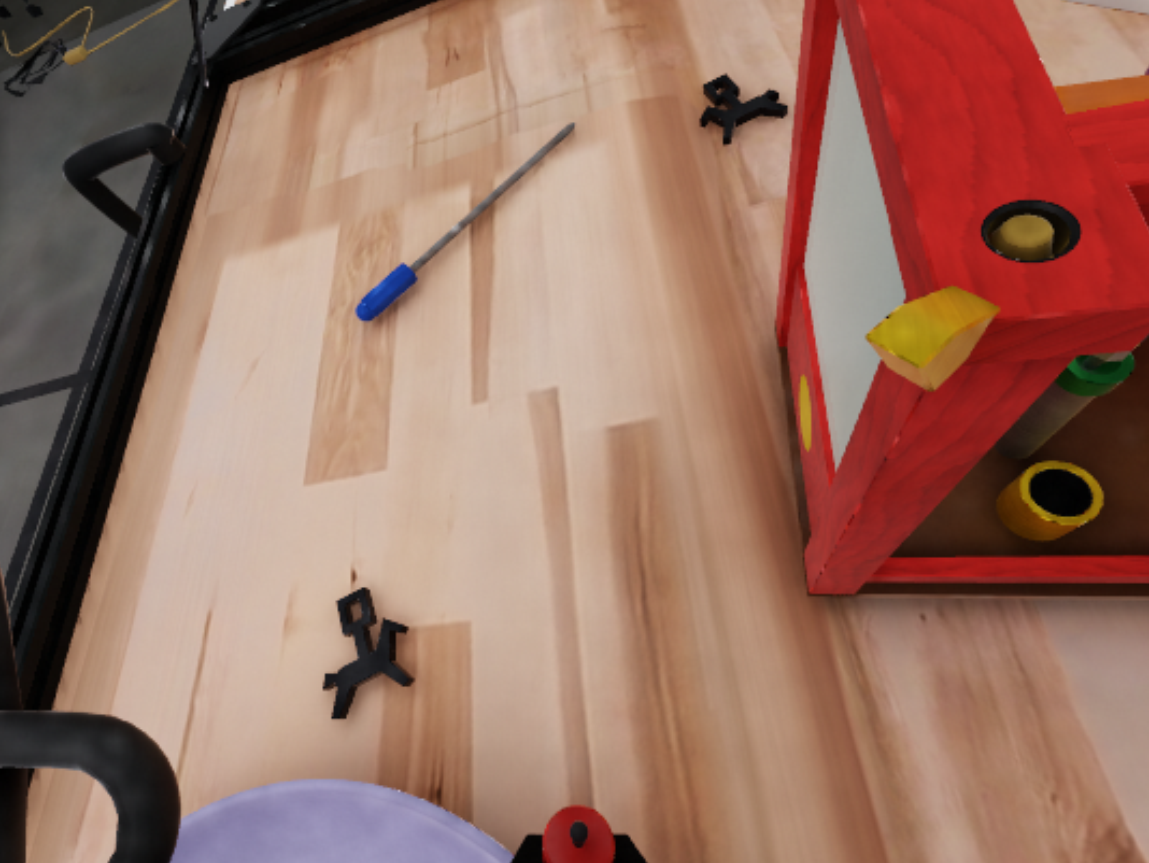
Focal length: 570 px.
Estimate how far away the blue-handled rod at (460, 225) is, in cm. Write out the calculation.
Real size: about 16.9 cm
Edge pixels: (358, 318), (574, 123)
Size in the image = sqrt((574 - 358)^2 + (318 - 123)^2) = 291 px
Depth = focal length * real size / size in the image = 570 * 16.9 / 291 = 33.1 cm
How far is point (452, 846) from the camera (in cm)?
18.0
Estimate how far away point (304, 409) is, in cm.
30.7
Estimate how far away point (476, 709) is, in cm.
21.7
